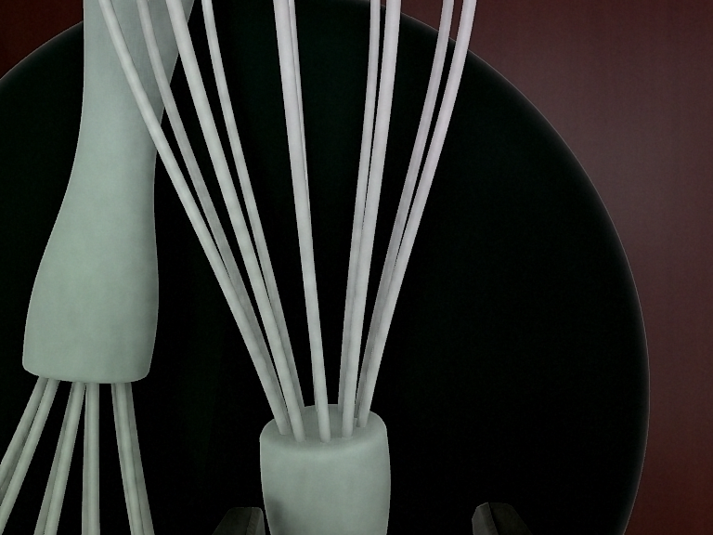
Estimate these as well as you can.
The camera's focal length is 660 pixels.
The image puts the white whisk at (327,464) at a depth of 9.6 centimeters.
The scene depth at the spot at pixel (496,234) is 11.6 centimeters.
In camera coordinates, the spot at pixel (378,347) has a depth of 10.0 centimeters.
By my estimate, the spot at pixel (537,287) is 11.5 centimeters from the camera.
